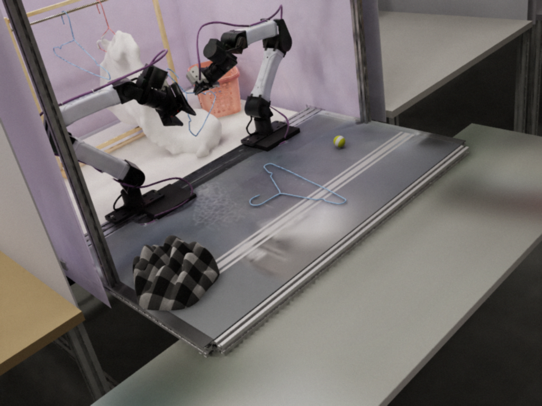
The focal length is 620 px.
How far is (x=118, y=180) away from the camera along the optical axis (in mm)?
1941

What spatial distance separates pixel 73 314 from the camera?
1.633m

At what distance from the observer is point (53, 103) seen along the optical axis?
143.4 cm

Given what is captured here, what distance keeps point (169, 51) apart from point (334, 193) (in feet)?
3.512

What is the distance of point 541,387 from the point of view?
2116 mm

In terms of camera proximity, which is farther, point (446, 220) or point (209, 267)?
point (446, 220)

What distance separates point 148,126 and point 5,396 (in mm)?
1244

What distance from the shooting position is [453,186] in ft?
6.332

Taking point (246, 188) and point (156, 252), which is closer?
point (156, 252)

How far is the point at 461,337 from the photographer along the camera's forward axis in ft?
7.787

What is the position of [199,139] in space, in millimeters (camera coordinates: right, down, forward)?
(-275, -242, 2378)

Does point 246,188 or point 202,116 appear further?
point 202,116

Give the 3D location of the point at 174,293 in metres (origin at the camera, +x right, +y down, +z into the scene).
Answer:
(-0.240, 0.226, 1.553)

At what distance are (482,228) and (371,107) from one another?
905 millimetres

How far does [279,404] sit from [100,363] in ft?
4.875

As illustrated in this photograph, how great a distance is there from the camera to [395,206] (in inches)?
72.14

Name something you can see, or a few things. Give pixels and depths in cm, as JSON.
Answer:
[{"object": "wooden clothes rack", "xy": [165, 42], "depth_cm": 254.5}, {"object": "checked cloth", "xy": [155, 269], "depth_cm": 158.4}]

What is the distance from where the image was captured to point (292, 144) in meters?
2.298
